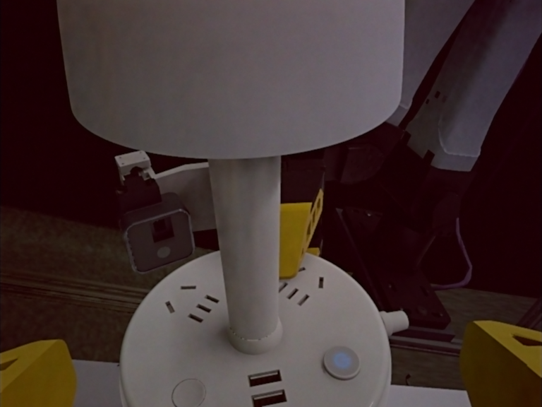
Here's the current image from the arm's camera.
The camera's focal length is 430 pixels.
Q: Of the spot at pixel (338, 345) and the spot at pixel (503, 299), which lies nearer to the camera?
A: spot at pixel (338, 345)
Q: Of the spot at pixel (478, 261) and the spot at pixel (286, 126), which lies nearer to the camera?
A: spot at pixel (286, 126)
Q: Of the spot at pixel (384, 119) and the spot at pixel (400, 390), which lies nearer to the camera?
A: spot at pixel (384, 119)
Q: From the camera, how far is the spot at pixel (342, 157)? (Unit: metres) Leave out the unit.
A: 0.351
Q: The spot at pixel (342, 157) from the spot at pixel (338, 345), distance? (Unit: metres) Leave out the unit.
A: 0.199
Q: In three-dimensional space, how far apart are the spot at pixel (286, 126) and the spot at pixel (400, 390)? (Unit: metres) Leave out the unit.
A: 0.345
